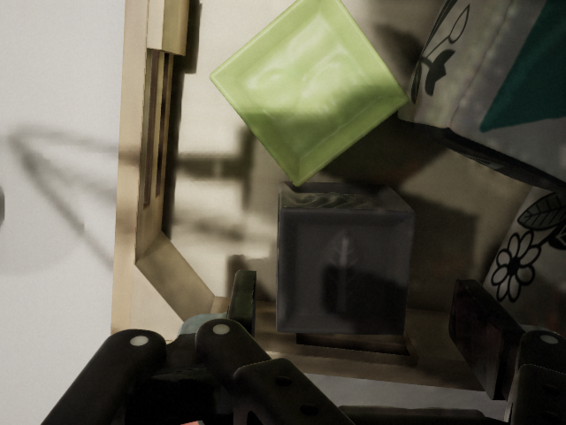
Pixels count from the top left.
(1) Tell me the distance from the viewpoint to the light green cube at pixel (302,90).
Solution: 18.3 cm
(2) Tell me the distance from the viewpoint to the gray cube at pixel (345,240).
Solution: 19.7 cm
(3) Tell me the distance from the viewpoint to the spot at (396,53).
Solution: 22.7 cm
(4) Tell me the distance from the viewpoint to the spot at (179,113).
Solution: 23.3 cm
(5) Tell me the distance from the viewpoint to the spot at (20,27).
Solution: 22.6 cm
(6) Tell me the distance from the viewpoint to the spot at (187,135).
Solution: 23.5 cm
